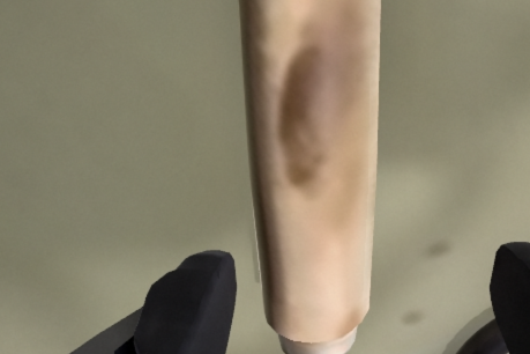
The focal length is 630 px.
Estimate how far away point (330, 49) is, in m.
0.10
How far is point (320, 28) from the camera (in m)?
0.09
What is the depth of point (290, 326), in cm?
13.2
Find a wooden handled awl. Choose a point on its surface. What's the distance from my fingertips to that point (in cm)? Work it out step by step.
Where the fingertips would meet: pixel (367, 296), depth ~ 8.8 cm
Wooden handled awl: pixel (323, 204), depth ~ 11.2 cm
Ahead = object depth - fingertip depth = 11.2 - 8.8 = 2.4 cm
Right of the fingertips ~ -0.6 cm
Down from the fingertips ~ -1.3 cm
Distance = sqrt(ahead**2 + right**2 + down**2) = sqrt(2.4**2 + (-0.6)**2 + (-1.3)**2) = 2.8 cm
